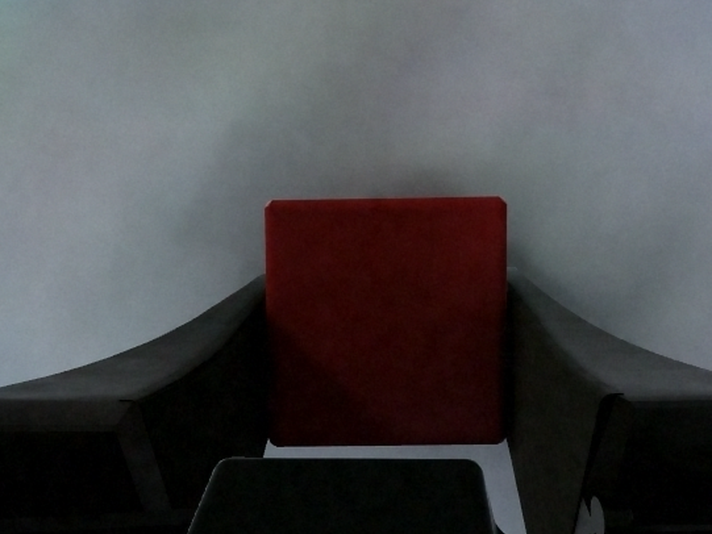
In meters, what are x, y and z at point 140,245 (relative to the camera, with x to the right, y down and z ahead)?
(-0.063, -0.006, 0.156)

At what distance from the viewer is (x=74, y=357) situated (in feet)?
0.525

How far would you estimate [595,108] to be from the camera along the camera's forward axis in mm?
140

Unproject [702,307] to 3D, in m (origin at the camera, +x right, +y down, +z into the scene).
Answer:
(0.101, 0.012, 0.138)

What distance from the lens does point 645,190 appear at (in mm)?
139

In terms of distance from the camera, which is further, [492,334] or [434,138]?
[434,138]

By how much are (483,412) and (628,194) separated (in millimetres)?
84

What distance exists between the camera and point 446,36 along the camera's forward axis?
0.144m

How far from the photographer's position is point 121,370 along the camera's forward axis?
75mm

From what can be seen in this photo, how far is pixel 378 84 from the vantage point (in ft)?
0.482

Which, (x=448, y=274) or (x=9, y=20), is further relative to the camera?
(x=9, y=20)

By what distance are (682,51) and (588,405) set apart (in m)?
0.128

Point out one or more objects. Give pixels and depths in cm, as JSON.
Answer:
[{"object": "red cube", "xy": [348, 284], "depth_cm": 10.0}]

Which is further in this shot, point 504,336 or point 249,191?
point 249,191

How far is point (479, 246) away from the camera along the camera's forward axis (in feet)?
0.319

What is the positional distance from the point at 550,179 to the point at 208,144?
0.328 ft

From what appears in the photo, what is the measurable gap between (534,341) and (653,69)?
0.342 feet

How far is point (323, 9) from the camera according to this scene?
0.485 ft
